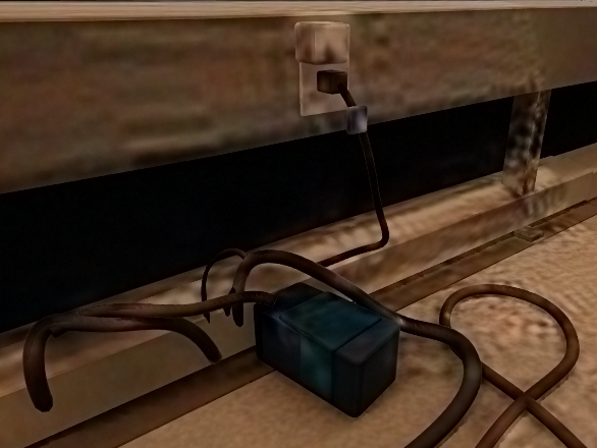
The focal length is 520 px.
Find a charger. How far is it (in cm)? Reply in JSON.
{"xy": [295, 333], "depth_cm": 52.9}
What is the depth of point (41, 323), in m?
0.438
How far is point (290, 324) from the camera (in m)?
0.532
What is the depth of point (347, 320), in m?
0.538
